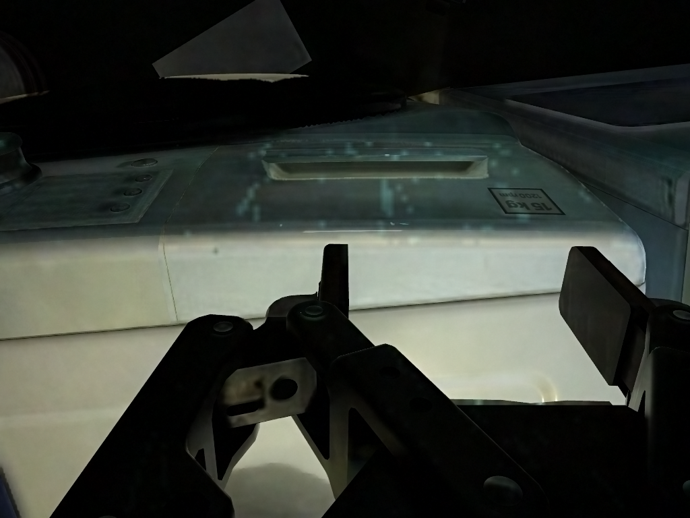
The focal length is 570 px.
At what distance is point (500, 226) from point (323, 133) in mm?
197

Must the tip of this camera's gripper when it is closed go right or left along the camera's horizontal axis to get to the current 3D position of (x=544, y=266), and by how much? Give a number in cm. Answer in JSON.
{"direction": "right", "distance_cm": 5.9}

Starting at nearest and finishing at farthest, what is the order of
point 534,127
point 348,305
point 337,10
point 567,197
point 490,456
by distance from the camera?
point 490,456 → point 348,305 → point 567,197 → point 534,127 → point 337,10

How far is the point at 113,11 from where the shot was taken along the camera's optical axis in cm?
115.7

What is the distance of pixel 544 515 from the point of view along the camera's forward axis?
0.222 feet

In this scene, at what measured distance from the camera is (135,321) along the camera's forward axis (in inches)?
10.33

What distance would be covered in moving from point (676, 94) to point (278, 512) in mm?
706

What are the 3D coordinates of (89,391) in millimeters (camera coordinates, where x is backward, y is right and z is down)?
(-274, -124, 64)

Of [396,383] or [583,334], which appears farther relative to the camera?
[583,334]

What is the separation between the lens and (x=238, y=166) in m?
0.33

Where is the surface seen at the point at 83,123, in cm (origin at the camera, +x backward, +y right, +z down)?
(-36.7, -16.9, -8.7)

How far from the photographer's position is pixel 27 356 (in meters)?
0.27

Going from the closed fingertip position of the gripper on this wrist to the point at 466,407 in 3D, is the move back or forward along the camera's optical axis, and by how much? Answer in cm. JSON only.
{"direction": "back", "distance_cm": 7.4}

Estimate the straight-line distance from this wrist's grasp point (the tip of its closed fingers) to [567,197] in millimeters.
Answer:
146

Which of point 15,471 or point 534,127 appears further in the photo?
point 534,127

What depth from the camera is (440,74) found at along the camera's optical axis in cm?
121.3

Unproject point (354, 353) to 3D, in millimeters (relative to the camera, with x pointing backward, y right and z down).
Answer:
(-98, 2, 16)

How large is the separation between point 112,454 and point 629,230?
9.73 inches

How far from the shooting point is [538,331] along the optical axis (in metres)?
0.27

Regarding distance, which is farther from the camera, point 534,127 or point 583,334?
point 534,127

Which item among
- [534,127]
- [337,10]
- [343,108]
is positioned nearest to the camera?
[343,108]

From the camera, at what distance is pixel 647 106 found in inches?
25.34

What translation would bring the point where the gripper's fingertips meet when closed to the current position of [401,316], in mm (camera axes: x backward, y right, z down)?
(-96, -5, 25)

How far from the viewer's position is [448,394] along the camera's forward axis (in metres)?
0.28

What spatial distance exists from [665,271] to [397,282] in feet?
0.85

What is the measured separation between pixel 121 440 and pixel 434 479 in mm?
46
